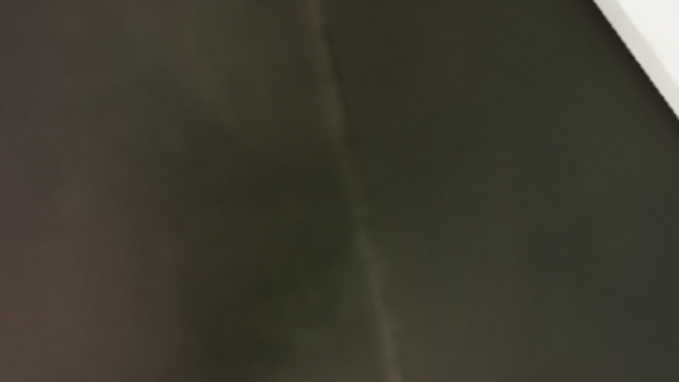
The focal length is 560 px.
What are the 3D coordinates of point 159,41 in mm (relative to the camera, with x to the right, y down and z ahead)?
(-44, -36, 132)

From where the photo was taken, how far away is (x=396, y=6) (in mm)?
143

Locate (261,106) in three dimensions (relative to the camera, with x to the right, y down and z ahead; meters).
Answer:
(-0.020, -0.020, 0.137)

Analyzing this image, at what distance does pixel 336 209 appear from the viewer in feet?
0.462

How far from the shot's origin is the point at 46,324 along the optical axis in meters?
0.127

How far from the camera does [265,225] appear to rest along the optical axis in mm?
137

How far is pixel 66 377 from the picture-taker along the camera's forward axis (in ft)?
0.420

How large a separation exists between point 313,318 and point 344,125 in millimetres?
49

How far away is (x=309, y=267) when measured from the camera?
0.458 ft

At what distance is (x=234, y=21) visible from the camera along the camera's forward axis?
0.443ft

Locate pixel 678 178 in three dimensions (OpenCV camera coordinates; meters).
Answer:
(0.080, -0.002, 0.157)

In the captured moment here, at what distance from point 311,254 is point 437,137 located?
42mm

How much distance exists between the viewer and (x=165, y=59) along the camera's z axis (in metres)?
0.132

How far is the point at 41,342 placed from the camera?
12.7 cm

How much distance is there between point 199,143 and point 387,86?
48 millimetres
